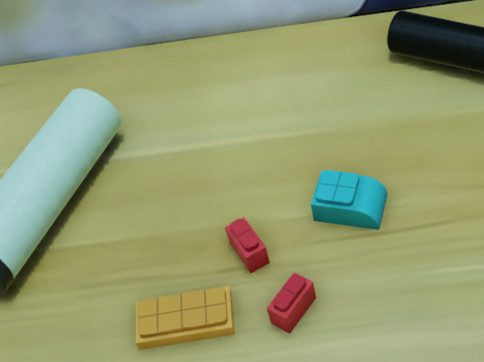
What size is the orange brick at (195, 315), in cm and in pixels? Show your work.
True size: about 6.4 cm
Opposite edges: (135, 325), (233, 309)
Size in the image = sqrt((233 - 135)^2 + (325 - 309)^2) = 99 px
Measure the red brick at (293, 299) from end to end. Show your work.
True size: about 3.7 cm
Opposite edges: (274, 325), (308, 279)
Size in the image = sqrt((308 - 274)^2 + (325 - 279)^2) = 57 px
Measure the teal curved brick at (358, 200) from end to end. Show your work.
True size: about 5.2 cm
Opposite edges: (313, 194), (385, 204)
Size in the image = sqrt((385 - 313)^2 + (204 - 194)^2) = 73 px
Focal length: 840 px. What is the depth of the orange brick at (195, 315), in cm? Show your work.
Distance from the camera = focal length * true size / size in the image = 840 * 6.4 / 99 = 54.3 cm
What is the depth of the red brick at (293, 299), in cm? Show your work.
Distance from the camera = focal length * true size / size in the image = 840 * 3.7 / 57 = 54.5 cm
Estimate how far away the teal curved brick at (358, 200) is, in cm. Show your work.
Distance from the camera = focal length * true size / size in the image = 840 * 5.2 / 73 = 59.8 cm
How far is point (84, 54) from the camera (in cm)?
75.3
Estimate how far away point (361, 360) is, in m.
0.524
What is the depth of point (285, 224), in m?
0.600
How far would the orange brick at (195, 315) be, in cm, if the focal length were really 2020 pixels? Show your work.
Distance from the camera = focal length * true size / size in the image = 2020 * 6.4 / 99 = 130.6 cm
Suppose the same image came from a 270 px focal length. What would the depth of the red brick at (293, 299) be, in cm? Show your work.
Distance from the camera = focal length * true size / size in the image = 270 * 3.7 / 57 = 17.5 cm
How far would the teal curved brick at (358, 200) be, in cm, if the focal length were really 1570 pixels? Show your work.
Distance from the camera = focal length * true size / size in the image = 1570 * 5.2 / 73 = 111.8 cm
